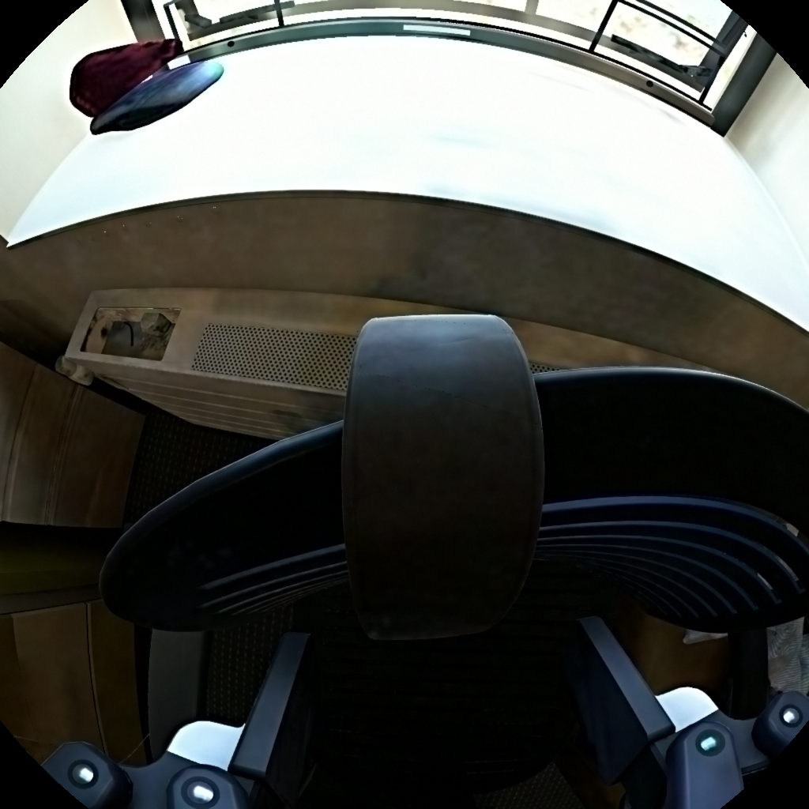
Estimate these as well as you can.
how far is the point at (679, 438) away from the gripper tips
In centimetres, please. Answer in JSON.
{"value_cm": 9.0}
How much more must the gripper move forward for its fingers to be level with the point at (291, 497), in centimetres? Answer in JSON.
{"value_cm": 0.7}
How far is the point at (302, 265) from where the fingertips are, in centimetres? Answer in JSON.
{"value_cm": 36.1}
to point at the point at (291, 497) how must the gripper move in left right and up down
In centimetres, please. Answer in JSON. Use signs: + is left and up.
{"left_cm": 3.4, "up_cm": 3.9}
